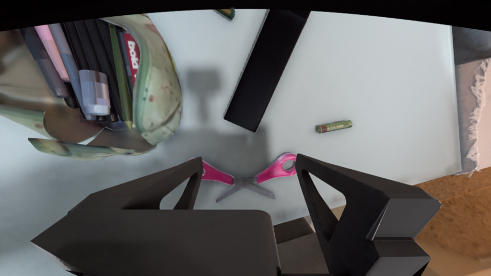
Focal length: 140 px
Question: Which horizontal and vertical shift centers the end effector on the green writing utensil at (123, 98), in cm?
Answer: left: 13.0, then up: 4.7

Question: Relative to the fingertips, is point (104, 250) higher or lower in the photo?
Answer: lower

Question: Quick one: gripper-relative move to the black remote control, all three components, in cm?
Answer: right: 2.1, then up: 7.1, then forward: 7.7

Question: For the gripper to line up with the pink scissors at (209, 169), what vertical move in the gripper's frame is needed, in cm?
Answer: down: 4.1

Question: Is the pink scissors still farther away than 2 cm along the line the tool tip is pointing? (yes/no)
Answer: yes

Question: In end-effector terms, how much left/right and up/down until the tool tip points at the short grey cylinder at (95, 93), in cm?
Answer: left: 15.4, then up: 5.4

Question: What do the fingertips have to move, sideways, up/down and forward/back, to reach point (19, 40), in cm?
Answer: left: 21.4, then up: 10.0, then forward: 5.2

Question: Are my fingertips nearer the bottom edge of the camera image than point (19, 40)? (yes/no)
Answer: yes

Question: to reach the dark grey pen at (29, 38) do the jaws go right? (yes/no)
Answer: no

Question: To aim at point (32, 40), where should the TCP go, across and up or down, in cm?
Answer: left: 20.2, then up: 9.9

